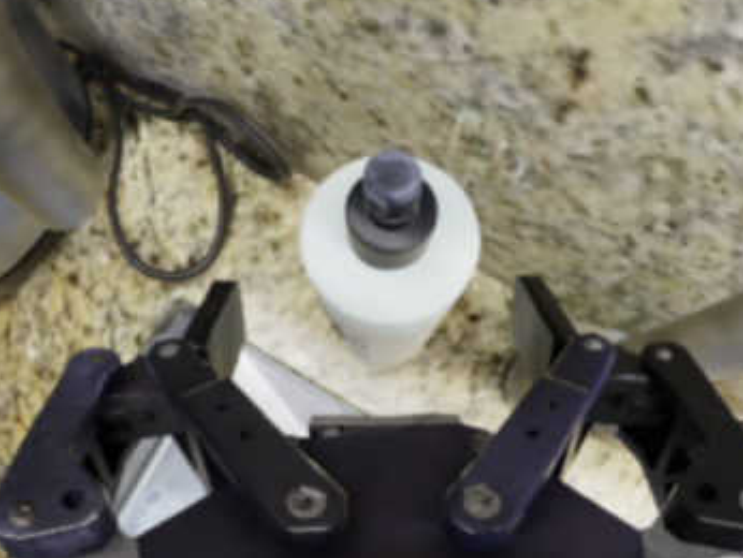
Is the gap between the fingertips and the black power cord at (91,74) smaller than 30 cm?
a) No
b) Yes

a) No

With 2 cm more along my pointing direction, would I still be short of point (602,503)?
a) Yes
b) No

a) Yes

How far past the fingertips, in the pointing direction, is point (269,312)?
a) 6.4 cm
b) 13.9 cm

b) 13.9 cm

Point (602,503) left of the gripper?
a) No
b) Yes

a) No

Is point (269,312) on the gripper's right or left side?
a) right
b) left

b) left

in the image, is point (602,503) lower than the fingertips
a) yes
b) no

a) yes

